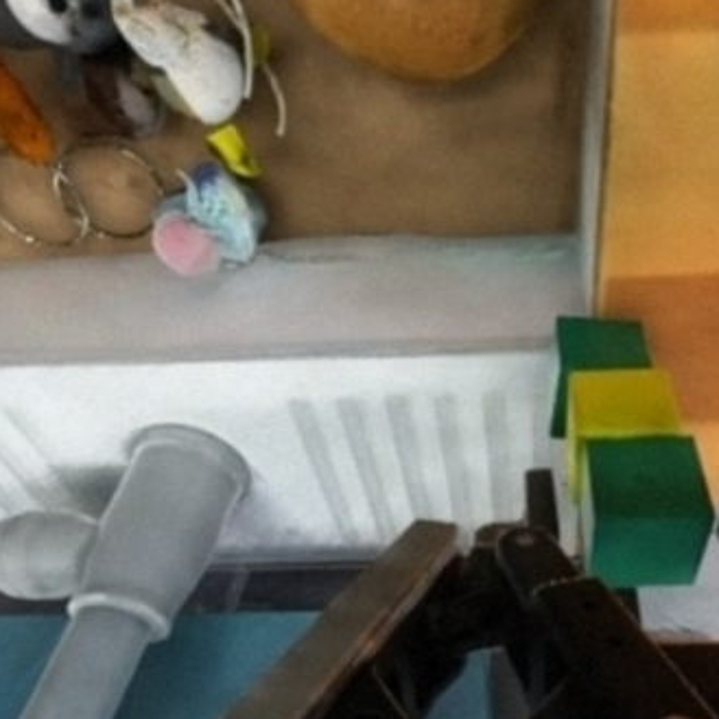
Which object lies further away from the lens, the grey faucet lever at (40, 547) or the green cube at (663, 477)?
Comparing the grey faucet lever at (40, 547) with the green cube at (663, 477), the object at greater depth is the grey faucet lever.
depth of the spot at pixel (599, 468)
The camera is separated from the spot at pixel (599, 468) by 14.4 centimetres.
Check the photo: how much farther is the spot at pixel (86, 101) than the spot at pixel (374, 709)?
Along the optical axis, the spot at pixel (86, 101) is offset behind the spot at pixel (374, 709) by 20.2 centimetres.
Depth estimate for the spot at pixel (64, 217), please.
The camera's distance to the spot at pixel (64, 217) comes out to 34.0 centimetres.
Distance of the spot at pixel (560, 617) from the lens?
The spot at pixel (560, 617) sits 7.9 centimetres from the camera.
